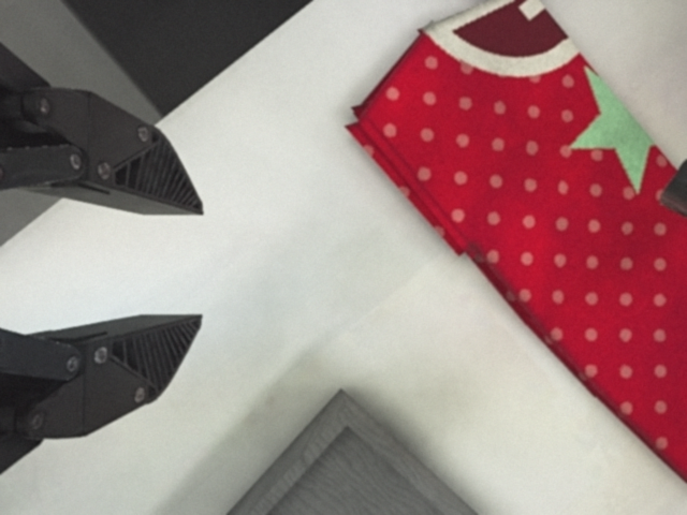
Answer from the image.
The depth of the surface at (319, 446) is 28.0 centimeters.
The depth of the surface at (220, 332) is 32.0 centimeters.
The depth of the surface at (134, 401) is 14.1 centimeters.
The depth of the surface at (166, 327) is 16.0 centimeters.
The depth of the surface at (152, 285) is 31.7 centimeters.
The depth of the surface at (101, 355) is 12.5 centimeters.
